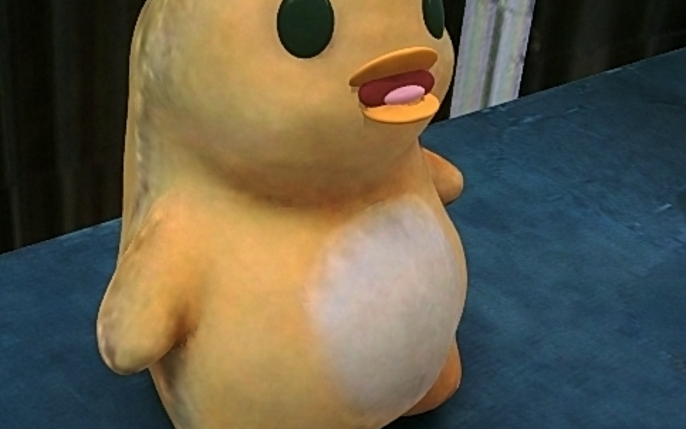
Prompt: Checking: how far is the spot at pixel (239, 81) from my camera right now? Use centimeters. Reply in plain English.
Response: About 29.4 cm from the camera.

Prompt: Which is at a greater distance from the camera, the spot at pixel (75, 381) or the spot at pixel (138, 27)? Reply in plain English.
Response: the spot at pixel (75, 381)

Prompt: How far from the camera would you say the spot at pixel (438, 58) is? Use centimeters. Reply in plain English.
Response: I'd say 31.6 cm.

